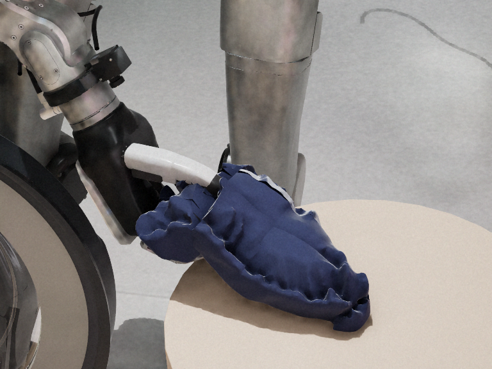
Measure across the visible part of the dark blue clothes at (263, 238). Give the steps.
Actual size ~ 21.2 cm
Endpoints: (160, 190), (368, 288)
Apparent size = sqrt((368 - 160)**2 + (288 - 190)**2) = 230 px
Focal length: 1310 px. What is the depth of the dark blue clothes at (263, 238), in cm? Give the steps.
Distance = focal length * actual size / apparent size = 1310 * 21.2 / 230 = 120.7 cm
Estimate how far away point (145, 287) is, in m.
1.897
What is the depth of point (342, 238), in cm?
122.3
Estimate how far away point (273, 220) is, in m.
1.138
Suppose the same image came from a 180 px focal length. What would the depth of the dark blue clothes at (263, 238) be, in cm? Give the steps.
Distance = focal length * actual size / apparent size = 180 * 21.2 / 230 = 16.6 cm
